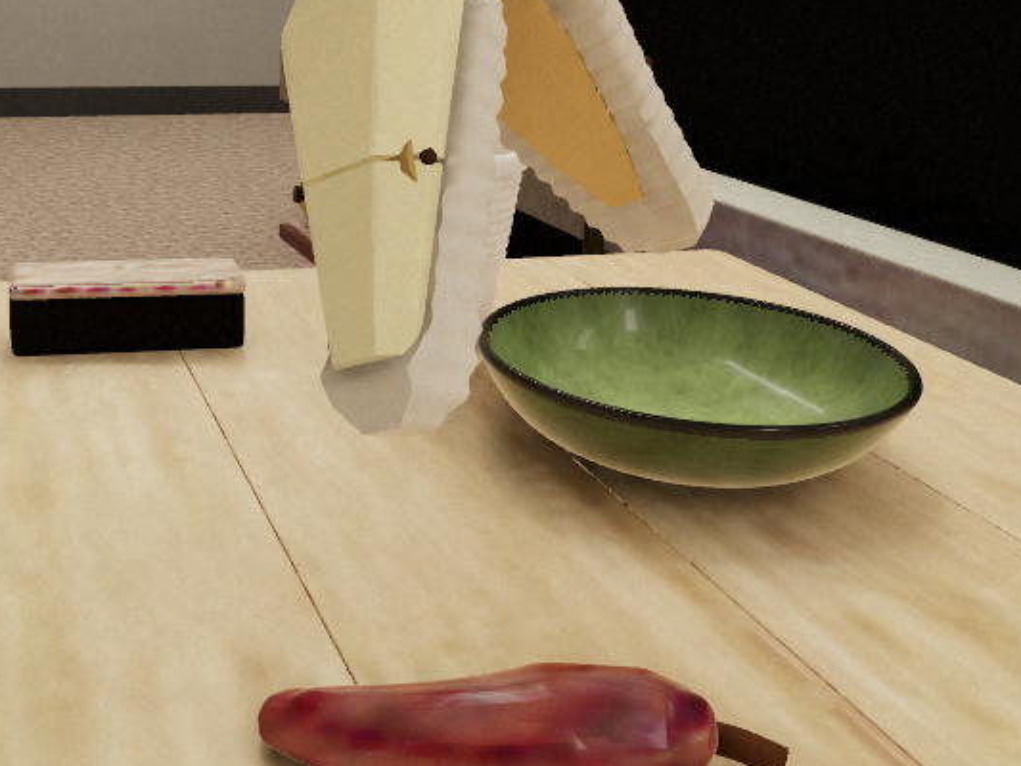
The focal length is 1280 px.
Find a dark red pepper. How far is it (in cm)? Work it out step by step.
Location: (631, 719)
Opposite edges: (262, 739), (771, 739)
Size in pixels = 771 − 262 = 509 px
True size ≈ 14.8 cm
Depth = focal length × true size / size in pixels = 1280 × 14.8 / 509 = 37.2 cm
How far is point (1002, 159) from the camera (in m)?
1.188
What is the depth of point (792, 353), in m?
0.672
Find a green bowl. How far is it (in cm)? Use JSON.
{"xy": [675, 401], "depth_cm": 66.5}
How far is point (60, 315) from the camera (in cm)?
70.4
